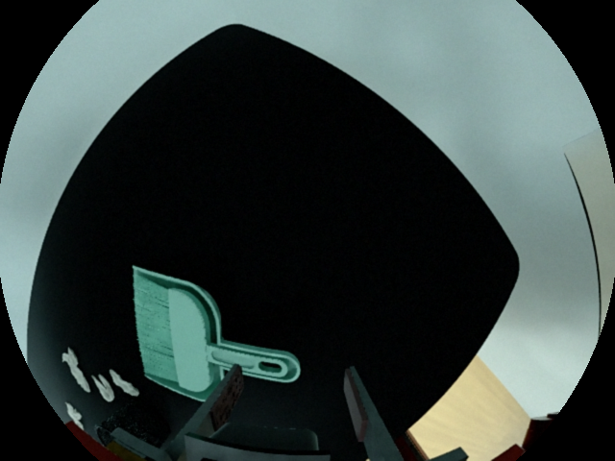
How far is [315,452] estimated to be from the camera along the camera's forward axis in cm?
2.3

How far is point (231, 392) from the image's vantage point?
9.5cm

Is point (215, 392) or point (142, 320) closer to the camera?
point (215, 392)

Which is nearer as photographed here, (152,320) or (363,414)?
(363,414)

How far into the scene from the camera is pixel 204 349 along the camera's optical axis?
6.81 inches

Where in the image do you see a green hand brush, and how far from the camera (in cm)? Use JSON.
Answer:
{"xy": [192, 369], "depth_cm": 17.2}

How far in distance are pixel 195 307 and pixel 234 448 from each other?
0.187 m

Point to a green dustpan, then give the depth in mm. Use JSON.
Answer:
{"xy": [167, 280], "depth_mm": 204}

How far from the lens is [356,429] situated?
7.5cm

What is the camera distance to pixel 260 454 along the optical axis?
0.022 meters

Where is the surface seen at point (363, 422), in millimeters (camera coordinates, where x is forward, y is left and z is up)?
(70, -27, -91)

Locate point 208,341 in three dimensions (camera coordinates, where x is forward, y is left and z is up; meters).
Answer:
(0.178, 0.099, -0.111)

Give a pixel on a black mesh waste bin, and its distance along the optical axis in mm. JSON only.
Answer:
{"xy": [139, 404], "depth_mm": 170}

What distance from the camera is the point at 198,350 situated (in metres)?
0.174

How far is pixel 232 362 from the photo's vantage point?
0.565 feet

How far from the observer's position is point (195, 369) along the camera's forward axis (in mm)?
172

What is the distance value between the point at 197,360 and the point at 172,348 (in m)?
0.039

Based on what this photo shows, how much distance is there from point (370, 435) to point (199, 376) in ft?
0.624

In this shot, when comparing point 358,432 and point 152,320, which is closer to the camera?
point 358,432

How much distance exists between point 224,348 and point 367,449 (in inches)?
6.26
